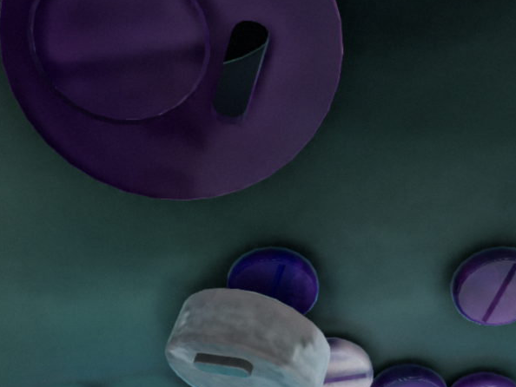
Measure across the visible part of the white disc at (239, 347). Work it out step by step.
Physical size ~ 2.2 cm
Edge pixels: (174, 326), (324, 376)
Size in the image = sqrt((324 - 174)**2 + (376 - 326)**2) = 158 px
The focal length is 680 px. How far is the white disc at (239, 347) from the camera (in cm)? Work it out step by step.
Depth = focal length * physical size / size in the image = 680 * 2.2 / 158 = 9.5 cm
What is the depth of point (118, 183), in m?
0.060
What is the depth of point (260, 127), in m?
0.057
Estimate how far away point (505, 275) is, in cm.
9.8
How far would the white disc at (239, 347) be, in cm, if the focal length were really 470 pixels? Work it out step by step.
Depth = focal length * physical size / size in the image = 470 * 2.2 / 158 = 6.5 cm
